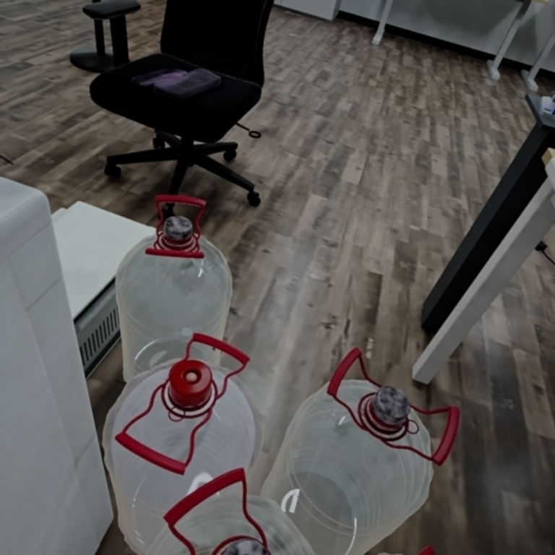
Between the water jug at column 183, row 446 and the purple package at column 197, row 82, the distance is 1.3 metres.
The distance separating point column 92, row 334 and the office chair at column 204, row 24 is roughly 1.3 metres.
Taking depth into account, point column 376, row 161 and point column 450, row 185 are 0.4 metres apart.
